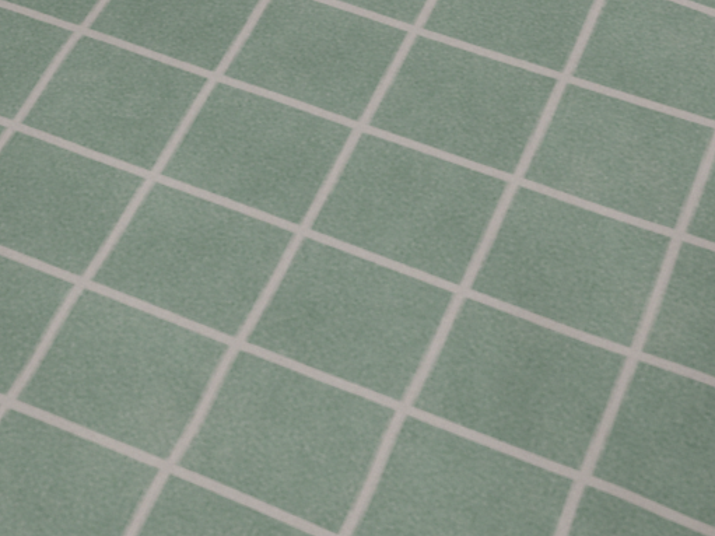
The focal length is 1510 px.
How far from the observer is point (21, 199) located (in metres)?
0.419

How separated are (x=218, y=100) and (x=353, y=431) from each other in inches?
4.44

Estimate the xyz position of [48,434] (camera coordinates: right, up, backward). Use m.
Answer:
(-0.078, -0.042, -0.382)

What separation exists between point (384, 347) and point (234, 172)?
70 mm

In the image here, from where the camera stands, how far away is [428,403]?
0.383 m

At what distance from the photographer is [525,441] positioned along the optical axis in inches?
14.87

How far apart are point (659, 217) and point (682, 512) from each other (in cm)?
8.4

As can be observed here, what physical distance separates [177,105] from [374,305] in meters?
0.088

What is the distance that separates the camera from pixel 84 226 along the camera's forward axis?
0.414 m

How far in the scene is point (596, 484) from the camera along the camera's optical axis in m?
0.372

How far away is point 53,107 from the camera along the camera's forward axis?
0.436 meters

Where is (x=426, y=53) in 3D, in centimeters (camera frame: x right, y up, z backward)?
(2.0, 6.3, -44.3)

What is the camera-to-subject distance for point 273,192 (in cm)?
41.8

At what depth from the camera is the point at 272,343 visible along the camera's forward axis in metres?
0.393

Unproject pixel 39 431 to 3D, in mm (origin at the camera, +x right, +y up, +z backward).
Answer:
(-81, -42, -382)

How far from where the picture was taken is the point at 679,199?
0.415m
